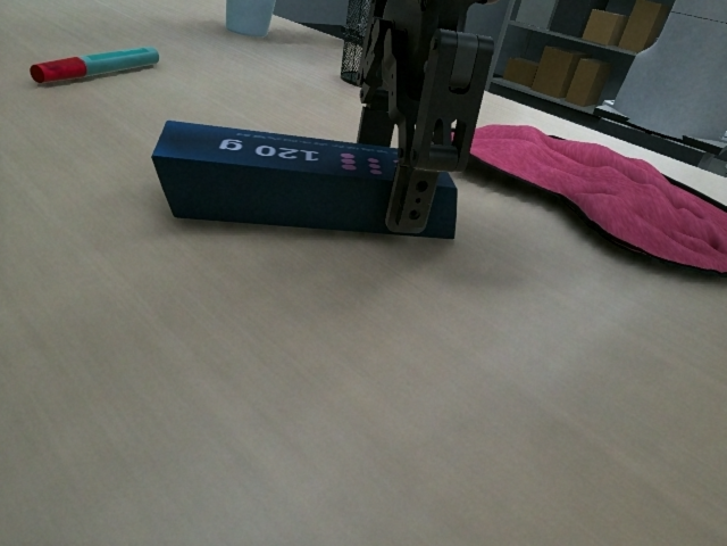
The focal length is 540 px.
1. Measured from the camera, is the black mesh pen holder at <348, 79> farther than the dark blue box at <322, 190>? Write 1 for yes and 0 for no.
1
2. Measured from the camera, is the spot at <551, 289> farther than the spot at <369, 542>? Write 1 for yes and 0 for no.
1
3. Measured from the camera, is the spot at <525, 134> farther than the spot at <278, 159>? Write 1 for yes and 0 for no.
1
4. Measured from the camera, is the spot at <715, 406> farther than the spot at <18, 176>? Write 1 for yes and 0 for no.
0
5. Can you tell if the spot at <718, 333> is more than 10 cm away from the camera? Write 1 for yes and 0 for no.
1
